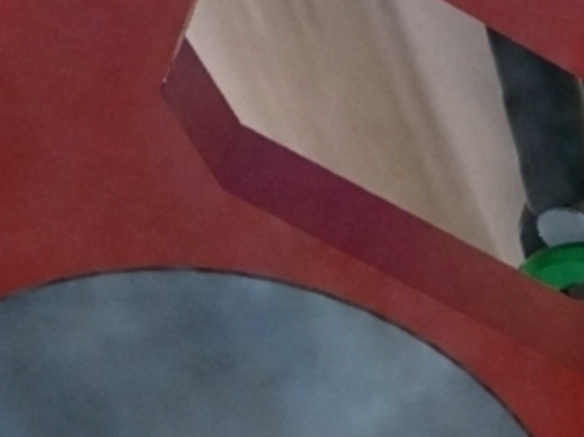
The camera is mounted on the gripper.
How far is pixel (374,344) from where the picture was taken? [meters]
0.083 m
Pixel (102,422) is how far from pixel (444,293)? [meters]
0.020 m
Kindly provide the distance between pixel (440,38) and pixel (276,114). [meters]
0.031 m
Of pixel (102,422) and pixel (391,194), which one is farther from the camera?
pixel (391,194)
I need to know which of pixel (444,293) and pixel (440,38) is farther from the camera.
pixel (440,38)
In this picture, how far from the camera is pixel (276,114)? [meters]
0.192 m
